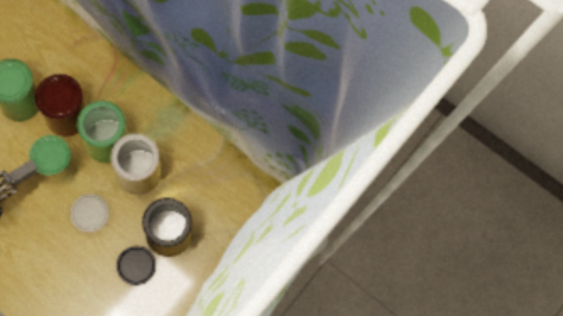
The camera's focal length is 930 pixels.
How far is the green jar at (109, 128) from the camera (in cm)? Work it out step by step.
True size ≈ 9.6 cm
Edges: (83, 139), (125, 122)
Size in the image = √((125 - 83)² + (139 - 122)²) = 45 px
Depth = focal length × true size / size in the image = 930 × 9.6 / 45 = 198.4 cm
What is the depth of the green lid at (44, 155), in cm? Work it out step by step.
True size ≈ 8.9 cm
Edges: (28, 155), (71, 155)
Size in the image = 71 - 28 = 43 px
Depth = focal length × true size / size in the image = 930 × 8.9 / 43 = 192.5 cm
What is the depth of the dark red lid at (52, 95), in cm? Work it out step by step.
True size ≈ 8.7 cm
Edges: (38, 95), (79, 95)
Size in the image = 79 - 38 = 41 px
Depth = focal length × true size / size in the image = 930 × 8.7 / 41 = 197.3 cm
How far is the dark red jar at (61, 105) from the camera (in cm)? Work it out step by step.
True size ≈ 9.9 cm
Edges: (40, 112), (84, 98)
Size in the image = √((84 - 40)² + (112 - 98)²) = 46 px
Depth = focal length × true size / size in the image = 930 × 9.9 / 46 = 200.2 cm
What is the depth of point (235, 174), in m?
2.076
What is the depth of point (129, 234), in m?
2.047
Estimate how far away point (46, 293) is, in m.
2.017
